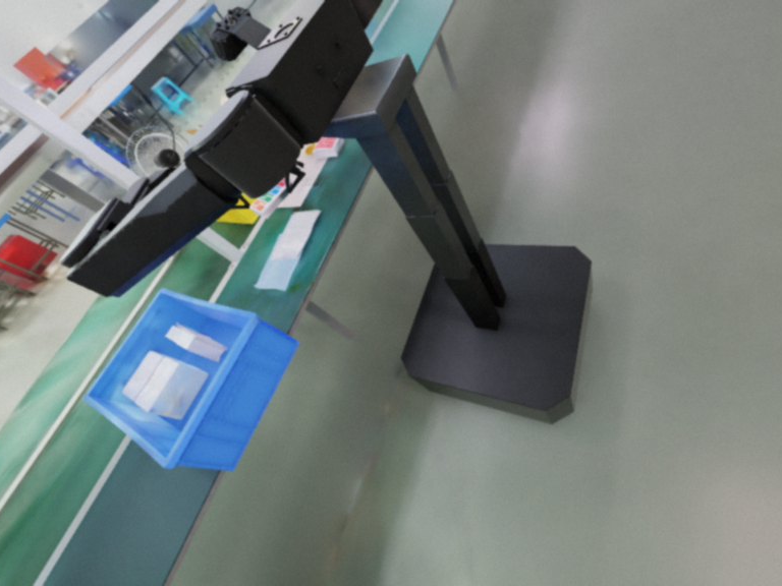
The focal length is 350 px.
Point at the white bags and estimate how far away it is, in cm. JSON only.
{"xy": [179, 381], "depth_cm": 94.2}
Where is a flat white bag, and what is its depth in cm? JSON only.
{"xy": [291, 245], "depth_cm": 113.9}
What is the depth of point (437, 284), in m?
1.455
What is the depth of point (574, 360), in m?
1.087
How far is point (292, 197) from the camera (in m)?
1.312
